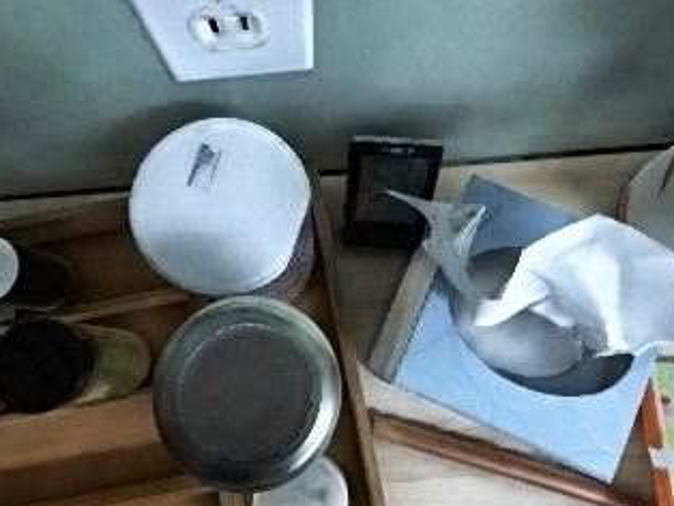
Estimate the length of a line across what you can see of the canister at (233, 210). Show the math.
Physical size ≈ 8.5 cm
Opposite edges: (128, 210), (311, 210)
Size in the image = 311 - 128 = 183 px
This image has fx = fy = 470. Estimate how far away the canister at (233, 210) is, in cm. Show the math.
Distance from the camera = focal length · physical size / size in the image = 470 · 8.5 / 183 = 21.8 cm
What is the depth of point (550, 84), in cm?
27.5
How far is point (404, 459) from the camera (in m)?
0.345
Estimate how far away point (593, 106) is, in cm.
30.6
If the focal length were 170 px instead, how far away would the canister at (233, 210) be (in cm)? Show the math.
Distance from the camera = focal length · physical size / size in the image = 170 · 8.5 / 183 = 7.9 cm
